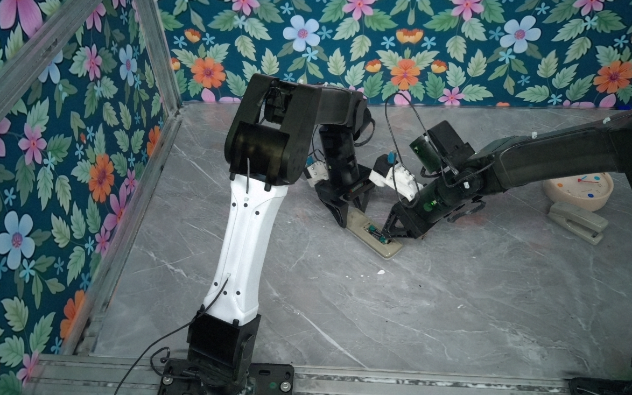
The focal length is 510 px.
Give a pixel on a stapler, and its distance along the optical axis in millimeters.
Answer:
(573, 217), 972 millimeters

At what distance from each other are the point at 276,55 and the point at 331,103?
0.553 metres

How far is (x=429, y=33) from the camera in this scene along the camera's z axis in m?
1.194

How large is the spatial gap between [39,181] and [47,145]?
64 millimetres

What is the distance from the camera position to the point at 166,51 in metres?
1.259

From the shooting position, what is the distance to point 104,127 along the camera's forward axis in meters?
1.044

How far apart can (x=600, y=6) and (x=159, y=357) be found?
1145 mm

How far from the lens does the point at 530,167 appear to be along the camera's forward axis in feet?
2.167

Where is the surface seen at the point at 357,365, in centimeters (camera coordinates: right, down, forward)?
(6.5, 26.5, 80.8)

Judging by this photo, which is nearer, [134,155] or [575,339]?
[575,339]

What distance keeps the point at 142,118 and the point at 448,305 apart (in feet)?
2.686

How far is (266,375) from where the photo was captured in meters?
0.773

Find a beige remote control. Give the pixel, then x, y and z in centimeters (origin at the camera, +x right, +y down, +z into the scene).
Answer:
[357,226], at (7.9, 5.6, 98.7)

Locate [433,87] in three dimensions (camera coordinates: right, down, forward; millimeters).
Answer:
(294, -277, 1289)

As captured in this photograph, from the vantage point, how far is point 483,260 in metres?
0.948

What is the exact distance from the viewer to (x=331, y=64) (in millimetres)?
1264

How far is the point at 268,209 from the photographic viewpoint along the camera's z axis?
2.132 feet

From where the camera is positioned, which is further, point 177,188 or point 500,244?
point 177,188

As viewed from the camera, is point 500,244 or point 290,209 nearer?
point 500,244
